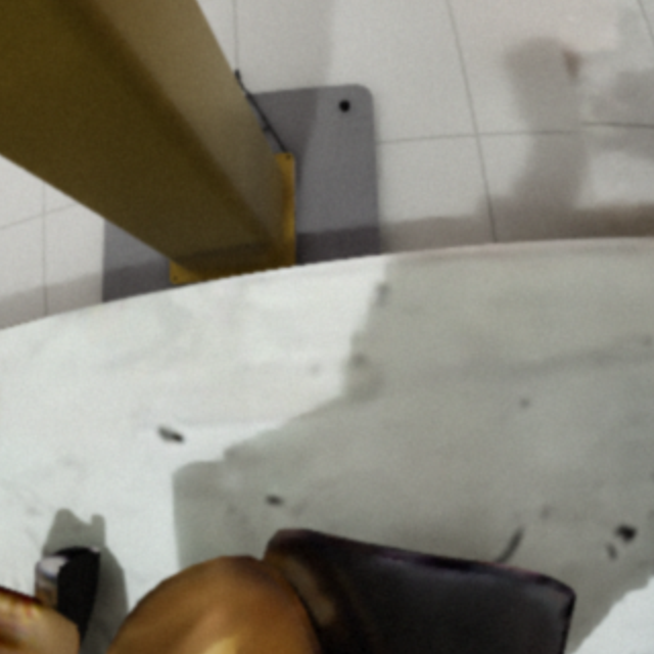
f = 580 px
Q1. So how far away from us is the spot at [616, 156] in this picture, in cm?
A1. 87.3 cm.

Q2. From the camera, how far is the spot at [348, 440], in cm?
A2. 16.3 cm.

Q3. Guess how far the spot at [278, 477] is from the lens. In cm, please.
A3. 16.4 cm.

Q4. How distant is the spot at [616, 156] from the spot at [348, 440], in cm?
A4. 91.2 cm.

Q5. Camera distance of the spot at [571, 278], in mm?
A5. 162 mm.

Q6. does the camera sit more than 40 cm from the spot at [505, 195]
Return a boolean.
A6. True

